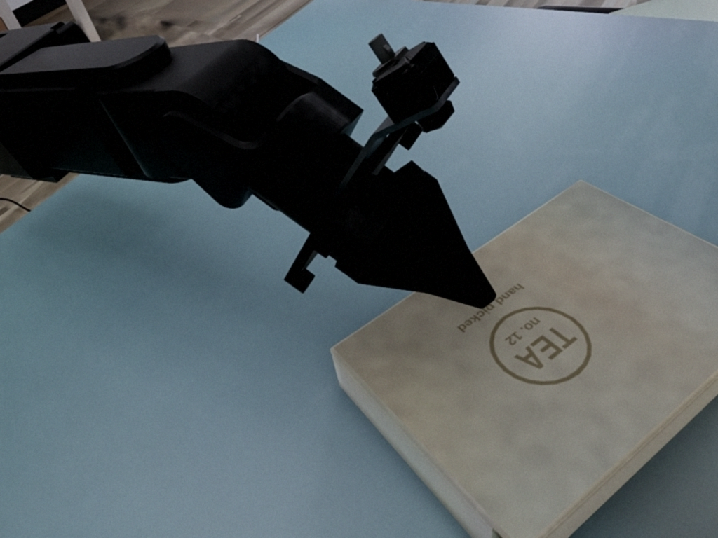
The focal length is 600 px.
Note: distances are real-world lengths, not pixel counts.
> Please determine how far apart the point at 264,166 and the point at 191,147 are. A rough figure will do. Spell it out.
Four centimetres.
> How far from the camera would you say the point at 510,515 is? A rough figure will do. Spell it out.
Twenty-seven centimetres.
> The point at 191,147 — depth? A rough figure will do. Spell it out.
Thirty-one centimetres.
